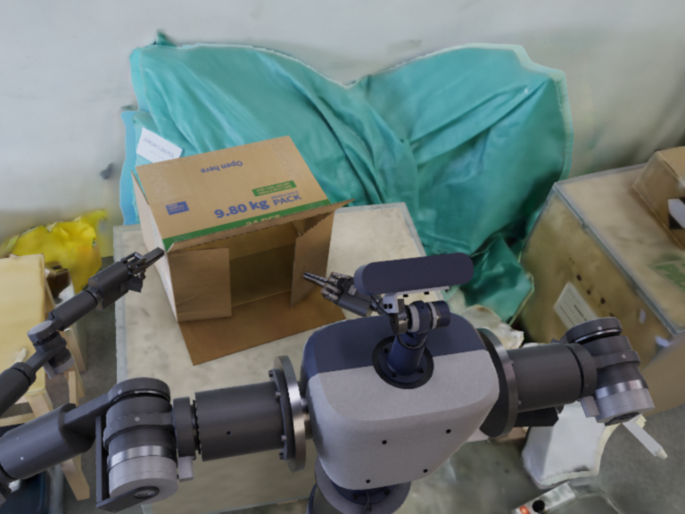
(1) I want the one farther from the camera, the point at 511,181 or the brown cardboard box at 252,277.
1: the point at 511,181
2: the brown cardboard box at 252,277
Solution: 1
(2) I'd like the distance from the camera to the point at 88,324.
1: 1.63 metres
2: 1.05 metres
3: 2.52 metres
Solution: 3
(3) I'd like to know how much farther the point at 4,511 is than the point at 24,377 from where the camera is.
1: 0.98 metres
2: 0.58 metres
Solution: 2
